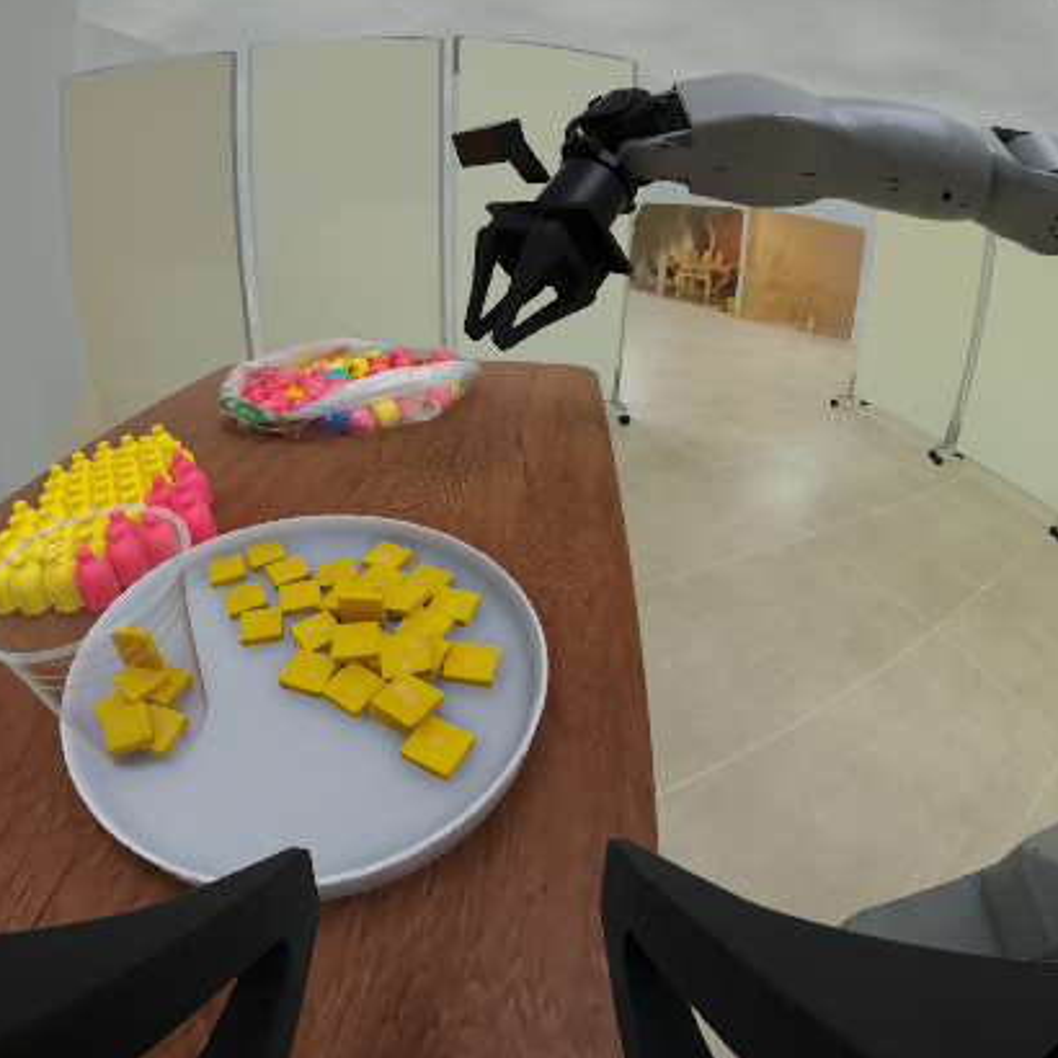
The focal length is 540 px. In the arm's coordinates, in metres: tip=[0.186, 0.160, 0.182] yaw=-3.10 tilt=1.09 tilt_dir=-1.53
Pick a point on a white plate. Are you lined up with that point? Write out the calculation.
White plate: pixel (357, 793)
Where the gripper would land if it went straight down: (470, 994)
Offset right in the picture ≈ -0.044 m
Offset up in the picture ≈ 0.074 m
Picture right, in the arm's axes = (cos(yaw), sin(yaw)) = (cos(-3.10), sin(-3.10)) = (-0.999, -0.042)
Picture up, in the arm's axes = (-sin(yaw), cos(yaw)) = (0.042, -0.999)
Move = offset right · picture right + offset up · picture up = -0.044 · (-0.999, -0.042) + 0.074 · (0.042, -0.999) = (0.047, -0.072) m
Goal = tip + move = (0.186, 0.160) + (0.047, -0.072) = (0.233, 0.088) m
Distance to move = √(0.047² + (-0.072)²) = 0.086 m
Lined up (within 0.02 m)? 0.086 ≥ 0.02, so no
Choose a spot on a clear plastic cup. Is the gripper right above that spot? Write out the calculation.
Clear plastic cup: pixel (117, 646)
Where the gripper would land if it went straight down: (470, 994)
Offset right in the picture ≈ -0.114 m
Offset up in the picture ≈ 0.071 m
Picture right, in the arm's axes = (cos(yaw), sin(yaw)) = (cos(-3.10), sin(-3.10)) = (-0.999, -0.042)
Picture up, in the arm's axes = (-sin(yaw), cos(yaw)) = (0.042, -0.999)
Move = offset right · picture right + offset up · picture up = -0.114 · (-0.999, -0.042) + 0.071 · (0.042, -0.999) = (0.117, -0.066) m
Goal = tip + move = (0.186, 0.160) + (0.117, -0.066) = (0.303, 0.094) m
Distance to move = √(0.117² + (-0.066)²) = 0.134 m
Lined up (within 0.02 m)? 0.134 ≥ 0.02, so no
